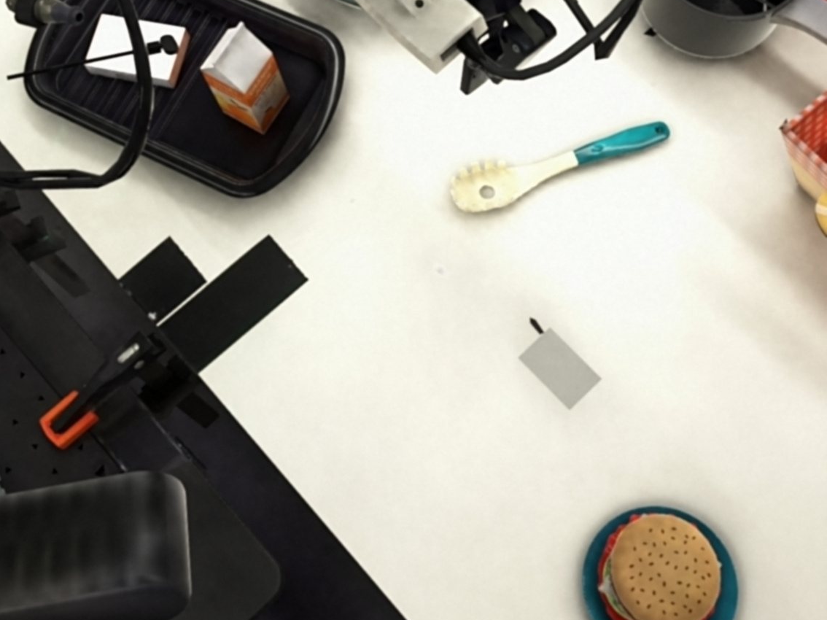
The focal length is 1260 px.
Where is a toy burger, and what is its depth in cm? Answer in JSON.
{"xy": [674, 579], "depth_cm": 76.2}
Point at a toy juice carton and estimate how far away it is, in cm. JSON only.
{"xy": [241, 63], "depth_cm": 90.6}
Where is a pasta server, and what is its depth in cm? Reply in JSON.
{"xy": [522, 176], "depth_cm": 93.6}
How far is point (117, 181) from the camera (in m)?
0.983
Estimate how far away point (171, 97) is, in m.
1.002
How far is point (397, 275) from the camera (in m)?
0.926
